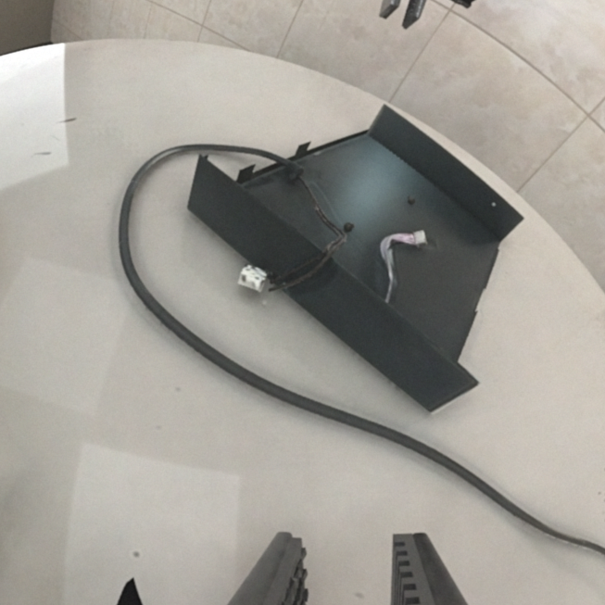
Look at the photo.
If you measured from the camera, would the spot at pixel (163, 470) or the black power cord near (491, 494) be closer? The spot at pixel (163, 470).
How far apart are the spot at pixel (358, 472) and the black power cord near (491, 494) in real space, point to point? Around 78 millimeters.
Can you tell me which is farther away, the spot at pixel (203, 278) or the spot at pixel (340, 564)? The spot at pixel (203, 278).
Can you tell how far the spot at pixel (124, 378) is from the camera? Around 138 millimeters.
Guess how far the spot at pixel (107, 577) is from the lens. Around 92 millimeters.
